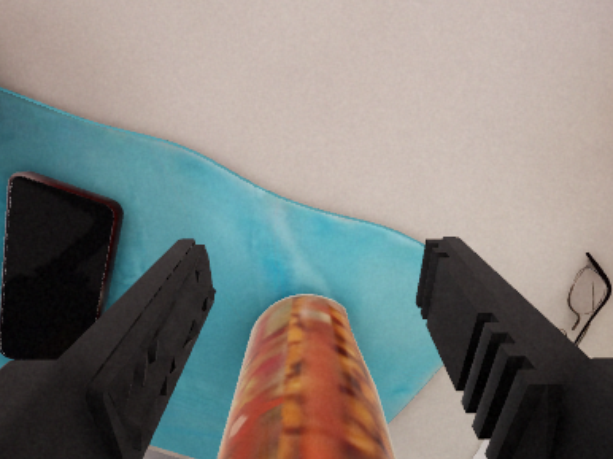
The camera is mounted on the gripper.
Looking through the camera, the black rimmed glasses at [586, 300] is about 27.5 centimeters away.
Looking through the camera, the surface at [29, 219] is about 24.6 centimeters away.
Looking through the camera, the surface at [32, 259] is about 25.5 centimeters away.
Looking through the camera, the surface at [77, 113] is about 24.1 centimeters away.
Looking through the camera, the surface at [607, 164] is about 25.0 centimeters away.
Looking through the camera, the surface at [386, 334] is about 28.6 centimeters away.
